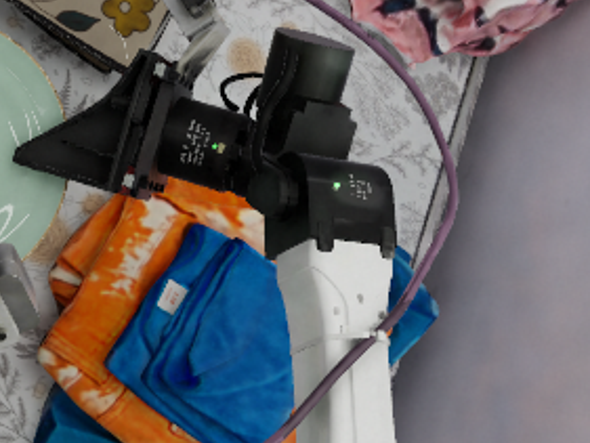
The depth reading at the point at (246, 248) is 1.25 m.
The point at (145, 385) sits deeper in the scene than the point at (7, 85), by 0.20 m.
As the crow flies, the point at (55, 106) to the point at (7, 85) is 0.04 m.
